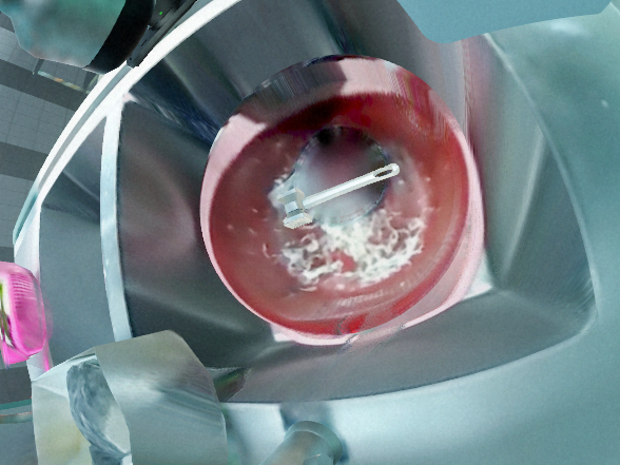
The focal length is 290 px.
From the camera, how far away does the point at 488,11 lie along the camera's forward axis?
0.429ft

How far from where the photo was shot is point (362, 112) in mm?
491

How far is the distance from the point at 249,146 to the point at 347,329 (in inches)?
14.93

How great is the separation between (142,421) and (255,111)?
0.492m

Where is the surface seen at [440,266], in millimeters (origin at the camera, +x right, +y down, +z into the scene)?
(156, 41, 315)

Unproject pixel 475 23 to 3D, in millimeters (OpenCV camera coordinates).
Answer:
(121, -156, 147)

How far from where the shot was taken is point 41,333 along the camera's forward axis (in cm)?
45.1

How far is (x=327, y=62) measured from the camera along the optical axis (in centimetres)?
40.8

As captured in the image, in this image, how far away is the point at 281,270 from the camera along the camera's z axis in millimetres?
524

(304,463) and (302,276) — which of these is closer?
(304,463)

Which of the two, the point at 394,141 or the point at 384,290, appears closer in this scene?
the point at 384,290

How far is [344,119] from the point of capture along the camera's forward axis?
0.516m

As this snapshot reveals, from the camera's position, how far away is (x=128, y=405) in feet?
0.437

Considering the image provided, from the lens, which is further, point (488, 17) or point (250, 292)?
point (250, 292)

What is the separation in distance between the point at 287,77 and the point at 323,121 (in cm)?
12.1

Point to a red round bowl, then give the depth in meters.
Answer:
(387, 221), 0.488 meters

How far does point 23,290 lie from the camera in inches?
16.69

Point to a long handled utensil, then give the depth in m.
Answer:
[296, 217], 0.508 m

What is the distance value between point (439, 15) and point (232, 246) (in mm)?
460
